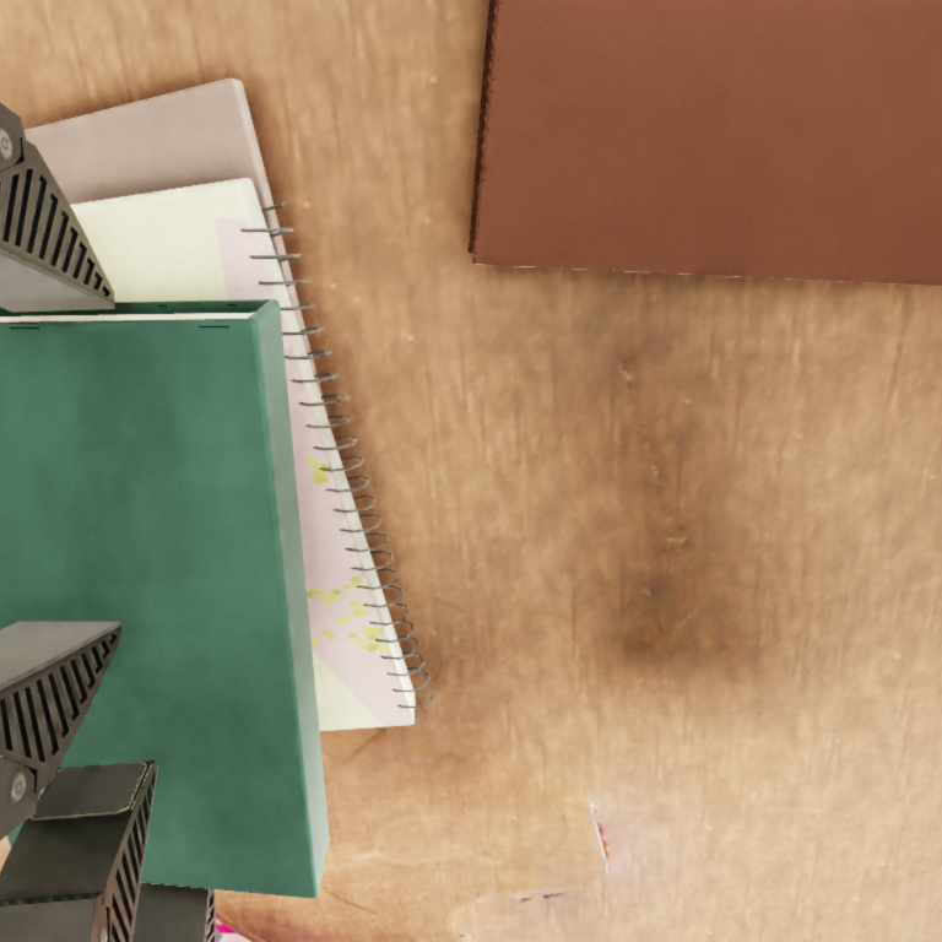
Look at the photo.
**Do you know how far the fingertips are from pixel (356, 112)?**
Approx. 5.2 inches

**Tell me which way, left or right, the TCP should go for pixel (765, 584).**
Right

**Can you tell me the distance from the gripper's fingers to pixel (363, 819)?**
Approx. 9.1 inches

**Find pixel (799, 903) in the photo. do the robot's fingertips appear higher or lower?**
Higher

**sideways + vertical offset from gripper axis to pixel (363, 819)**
Right: 2.5 inches; down: 6.5 inches

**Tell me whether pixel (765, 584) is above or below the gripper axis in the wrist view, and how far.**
Down: 1.8 inches

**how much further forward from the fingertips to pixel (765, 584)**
Approx. 3.9 inches

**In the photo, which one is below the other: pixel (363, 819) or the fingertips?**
Pixel (363, 819)

